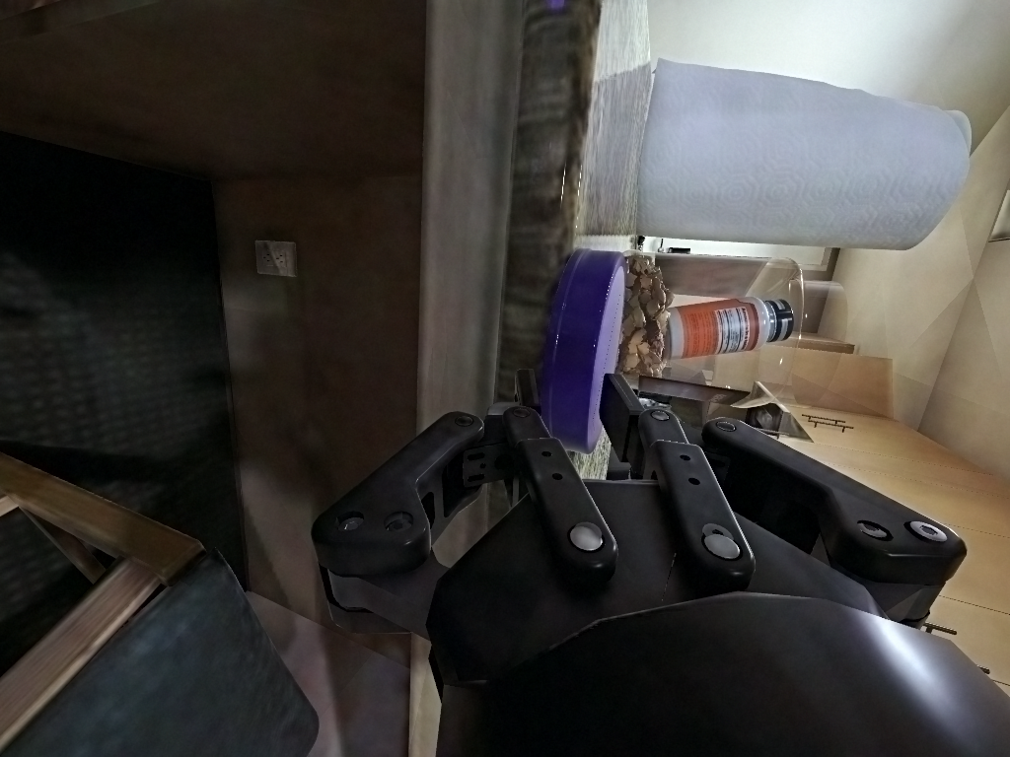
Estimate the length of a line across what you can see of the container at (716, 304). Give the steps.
Real span ≈ 12.6 cm
Edges: (727, 405), (737, 256)
Apparent span = sqrt((737 - 727)^2 + (405 - 256)^2) = 149 px
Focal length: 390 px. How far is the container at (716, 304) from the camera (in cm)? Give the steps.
Depth = focal length * real span / apparent span = 390 * 12.6 / 149 = 33.0 cm
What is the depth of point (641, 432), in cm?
12.3
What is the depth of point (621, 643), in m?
0.04
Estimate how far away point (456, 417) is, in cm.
12.3
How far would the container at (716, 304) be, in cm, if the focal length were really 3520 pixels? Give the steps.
Depth = focal length * real span / apparent span = 3520 * 12.6 / 149 = 297.7 cm
